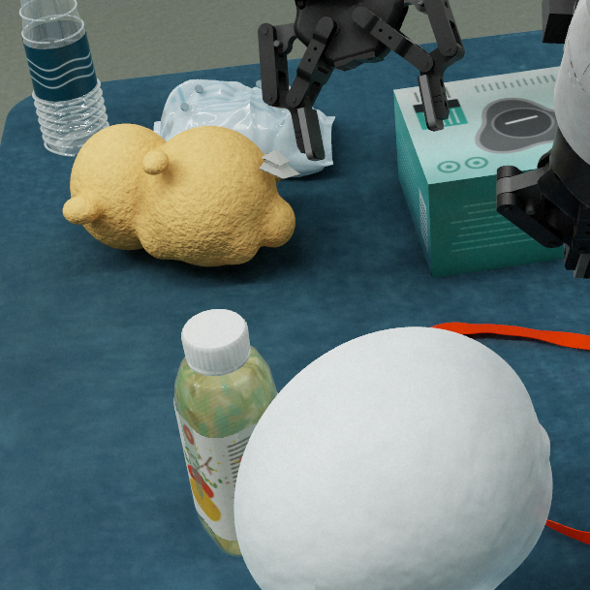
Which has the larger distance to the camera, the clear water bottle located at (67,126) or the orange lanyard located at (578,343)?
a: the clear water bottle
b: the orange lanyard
a

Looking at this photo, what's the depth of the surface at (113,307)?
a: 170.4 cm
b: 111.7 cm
b

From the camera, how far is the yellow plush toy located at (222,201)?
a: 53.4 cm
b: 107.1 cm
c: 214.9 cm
b

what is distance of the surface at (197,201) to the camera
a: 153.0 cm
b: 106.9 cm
b

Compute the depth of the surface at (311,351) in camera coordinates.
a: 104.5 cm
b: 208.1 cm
a

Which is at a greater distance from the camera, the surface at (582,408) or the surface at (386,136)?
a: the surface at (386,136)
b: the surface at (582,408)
a

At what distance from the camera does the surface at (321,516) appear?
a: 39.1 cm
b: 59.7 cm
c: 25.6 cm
b

